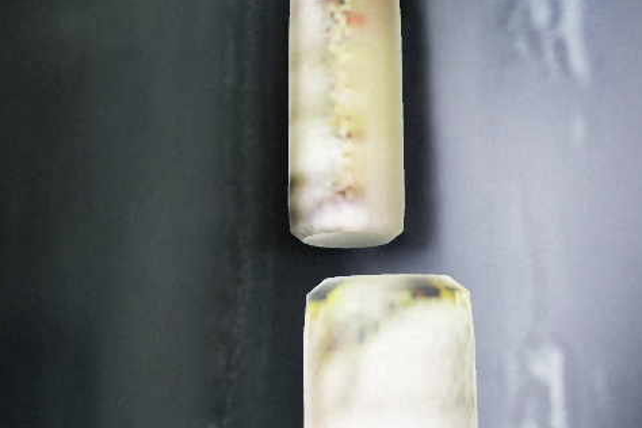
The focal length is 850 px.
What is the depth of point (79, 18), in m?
0.19
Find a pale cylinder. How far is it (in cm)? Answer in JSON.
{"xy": [371, 378], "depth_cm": 9.9}
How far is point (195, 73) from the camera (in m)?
0.21
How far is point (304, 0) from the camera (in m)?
0.19
